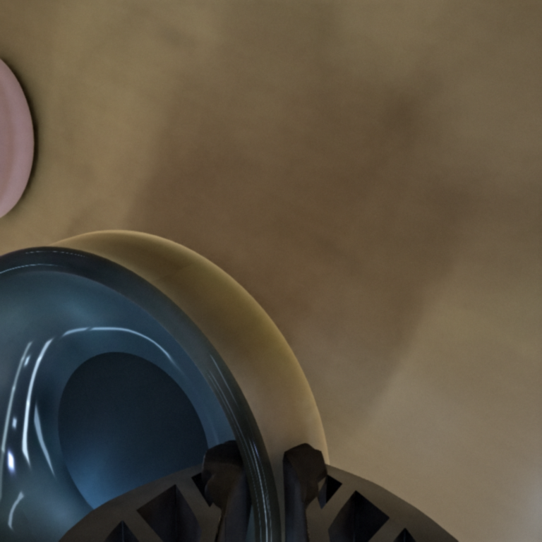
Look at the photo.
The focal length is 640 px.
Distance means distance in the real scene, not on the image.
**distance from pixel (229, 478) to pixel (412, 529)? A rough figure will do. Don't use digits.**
Three centimetres

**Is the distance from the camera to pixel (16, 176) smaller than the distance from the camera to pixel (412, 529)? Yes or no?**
No

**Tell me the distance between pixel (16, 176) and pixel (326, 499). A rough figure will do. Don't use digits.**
Seventeen centimetres

